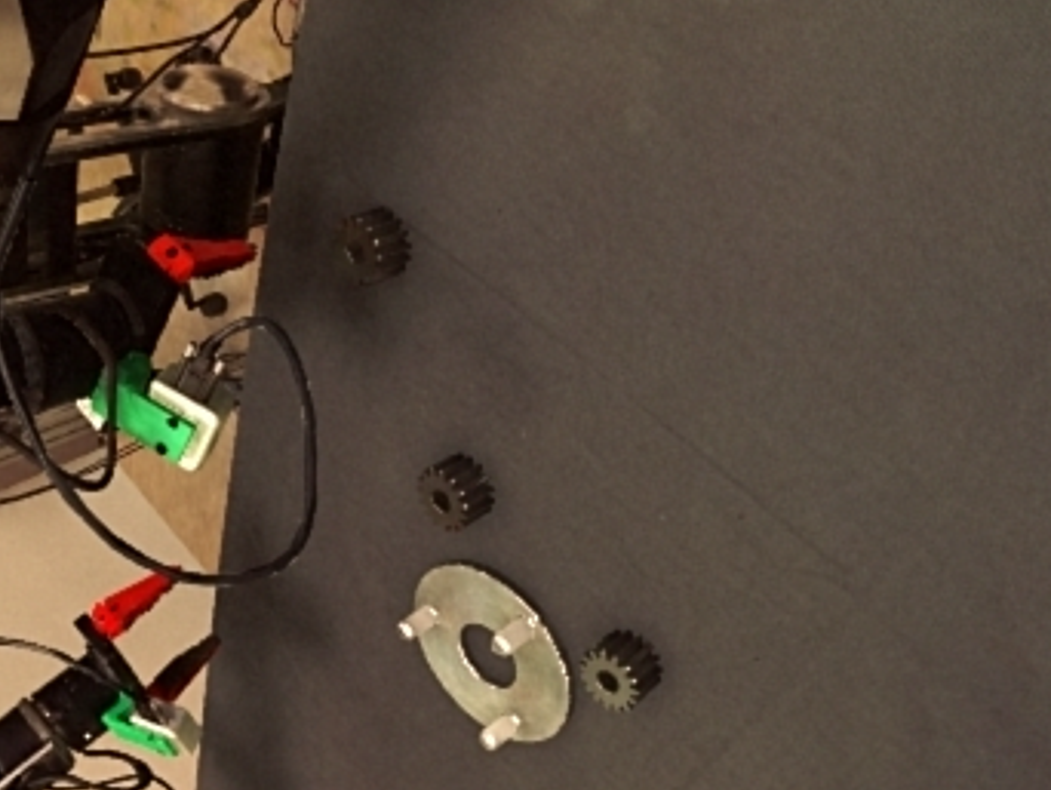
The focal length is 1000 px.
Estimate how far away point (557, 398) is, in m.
0.53
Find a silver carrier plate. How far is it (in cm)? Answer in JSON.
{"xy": [539, 653], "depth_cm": 59.1}
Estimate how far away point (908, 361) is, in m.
0.37
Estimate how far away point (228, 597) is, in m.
0.92
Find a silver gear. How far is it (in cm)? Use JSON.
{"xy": [619, 659], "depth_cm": 51.8}
